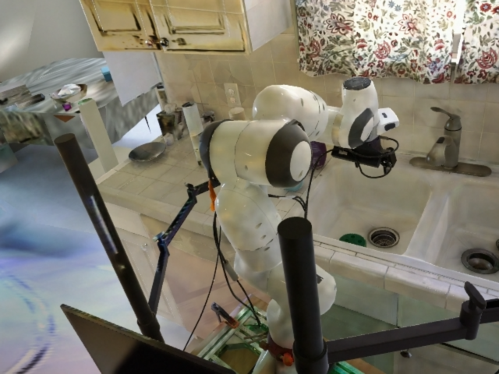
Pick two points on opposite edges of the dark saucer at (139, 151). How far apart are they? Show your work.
Real size ≈ 17.8 cm
Edge pixels: (128, 158), (165, 145)
Apparent size = √((165 − 128)² + (158 − 145)²) = 39 px
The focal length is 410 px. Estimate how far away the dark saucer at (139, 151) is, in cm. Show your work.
Depth = focal length × real size ÷ apparent size = 410 × 17.8 ÷ 39 = 187.1 cm
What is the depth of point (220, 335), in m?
1.239
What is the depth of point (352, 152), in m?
1.115
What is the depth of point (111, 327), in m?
0.758
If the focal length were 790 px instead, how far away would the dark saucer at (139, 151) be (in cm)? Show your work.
Depth = focal length × real size ÷ apparent size = 790 × 17.8 ÷ 39 = 360.6 cm
